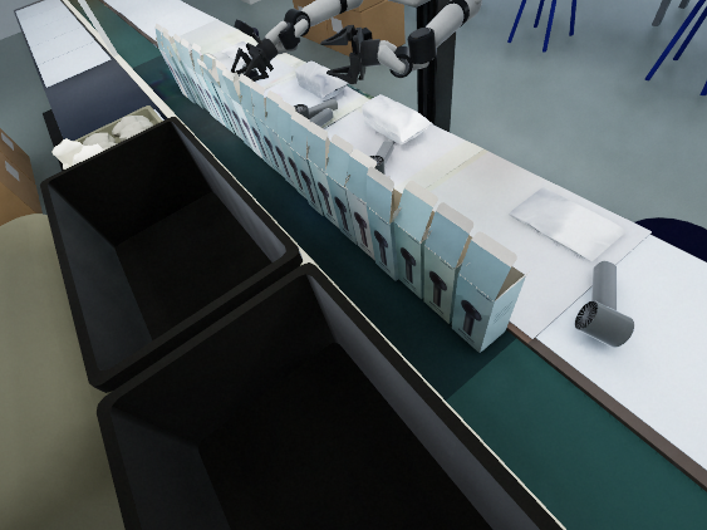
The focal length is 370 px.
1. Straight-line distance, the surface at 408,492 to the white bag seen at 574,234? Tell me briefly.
roughly 588 mm
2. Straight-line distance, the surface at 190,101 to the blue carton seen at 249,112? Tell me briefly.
roughly 679 mm
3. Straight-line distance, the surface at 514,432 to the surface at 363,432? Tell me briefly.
roughly 237 mm
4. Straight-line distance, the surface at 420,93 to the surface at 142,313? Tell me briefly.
roughly 1349 mm
